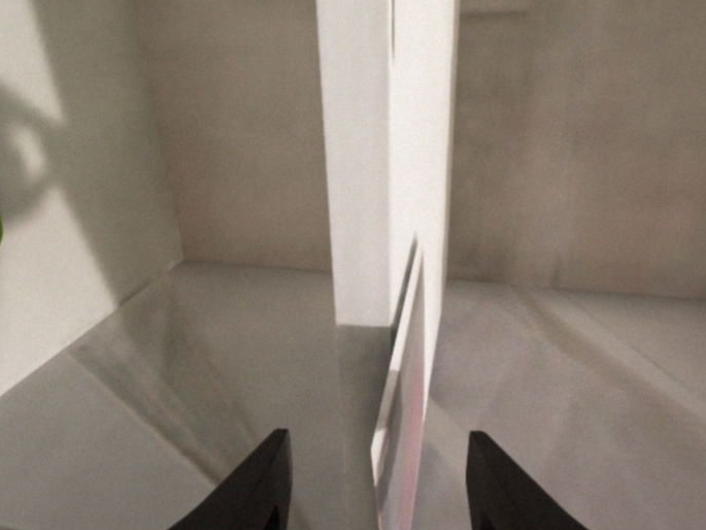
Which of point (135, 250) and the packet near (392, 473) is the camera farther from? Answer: It's point (135, 250).
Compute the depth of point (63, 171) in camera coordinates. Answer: It's roughly 32.9 centimetres from the lens.
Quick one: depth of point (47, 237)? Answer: 32.1 centimetres from the camera.
